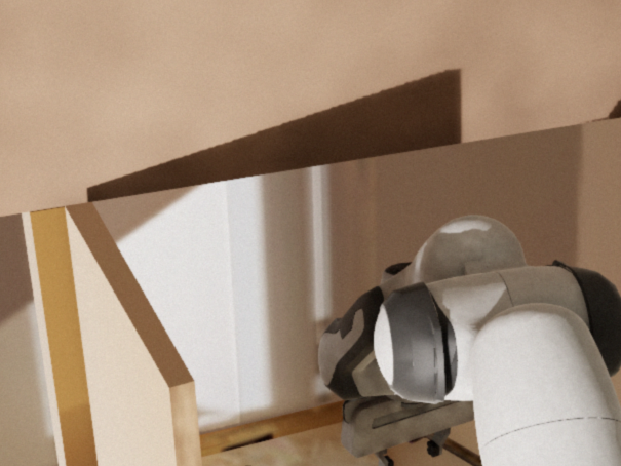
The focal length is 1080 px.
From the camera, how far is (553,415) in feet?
2.490

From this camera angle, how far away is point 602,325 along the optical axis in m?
0.889

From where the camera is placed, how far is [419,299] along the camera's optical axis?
0.896m

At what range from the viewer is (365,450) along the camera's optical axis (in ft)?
4.645

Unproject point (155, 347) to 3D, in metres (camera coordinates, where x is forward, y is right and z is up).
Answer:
(0.722, -0.103, -0.076)

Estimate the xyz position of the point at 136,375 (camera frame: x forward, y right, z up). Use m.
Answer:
(0.774, -0.125, -0.102)

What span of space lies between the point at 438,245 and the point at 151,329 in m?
0.339

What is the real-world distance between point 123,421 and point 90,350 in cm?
12.3

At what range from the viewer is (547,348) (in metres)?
0.786

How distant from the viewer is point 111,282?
814 millimetres

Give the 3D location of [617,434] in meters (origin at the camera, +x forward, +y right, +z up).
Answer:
(0.766, 0.219, -0.144)

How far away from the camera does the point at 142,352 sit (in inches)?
29.05

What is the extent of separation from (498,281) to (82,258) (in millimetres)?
351

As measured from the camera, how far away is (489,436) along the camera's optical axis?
2.579 feet

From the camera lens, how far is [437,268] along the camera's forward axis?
985mm

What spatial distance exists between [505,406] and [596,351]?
0.087 meters
